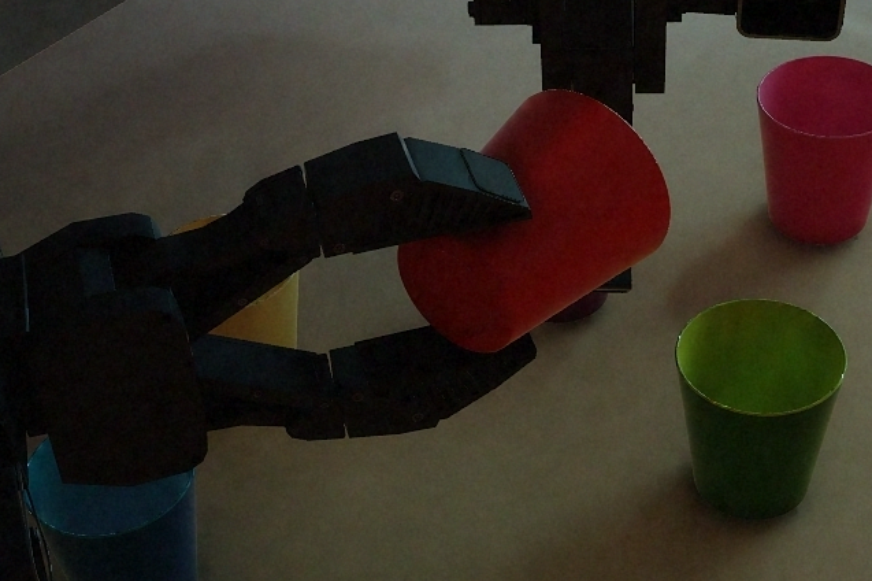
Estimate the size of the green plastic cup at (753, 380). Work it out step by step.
Real size: about 10.2 cm
Opposite edges: (712, 506), (779, 301)
Size in pixels = sqrt((779 - 712)^2 + (506 - 301)^2) = 216 px
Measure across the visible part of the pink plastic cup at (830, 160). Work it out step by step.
Real size: about 10.3 cm
Opposite edges: (830, 56), (830, 243)
Size in pixels = 243 - 56 = 187 px
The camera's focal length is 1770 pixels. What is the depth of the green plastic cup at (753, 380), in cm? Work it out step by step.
Depth = focal length * real size / size in pixels = 1770 * 10.2 / 216 = 83.6 cm
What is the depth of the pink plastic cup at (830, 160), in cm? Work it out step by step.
Depth = focal length * real size / size in pixels = 1770 * 10.3 / 187 = 97.5 cm
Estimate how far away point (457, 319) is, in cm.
65.0
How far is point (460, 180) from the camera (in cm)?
60.9
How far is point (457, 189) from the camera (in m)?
0.605
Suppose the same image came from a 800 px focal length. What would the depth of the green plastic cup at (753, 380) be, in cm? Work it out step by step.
Depth = focal length * real size / size in pixels = 800 * 10.2 / 216 = 37.8 cm
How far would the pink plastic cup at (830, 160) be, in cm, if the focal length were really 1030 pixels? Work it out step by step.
Depth = focal length * real size / size in pixels = 1030 * 10.3 / 187 = 56.7 cm
